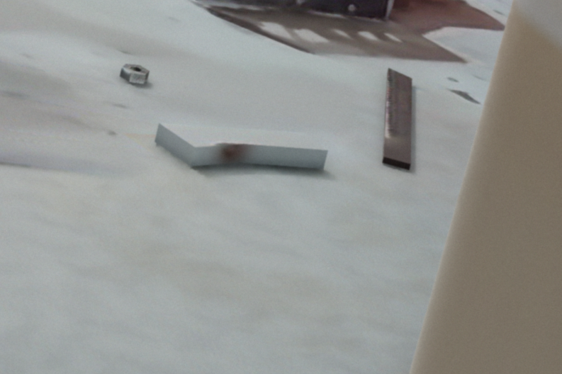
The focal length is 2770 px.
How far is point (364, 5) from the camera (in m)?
1.930
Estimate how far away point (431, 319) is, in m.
1.331
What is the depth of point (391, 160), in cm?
167.1
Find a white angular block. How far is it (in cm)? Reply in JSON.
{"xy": [269, 152], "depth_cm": 162.7}
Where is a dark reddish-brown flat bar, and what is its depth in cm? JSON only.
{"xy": [399, 112], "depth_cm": 175.1}
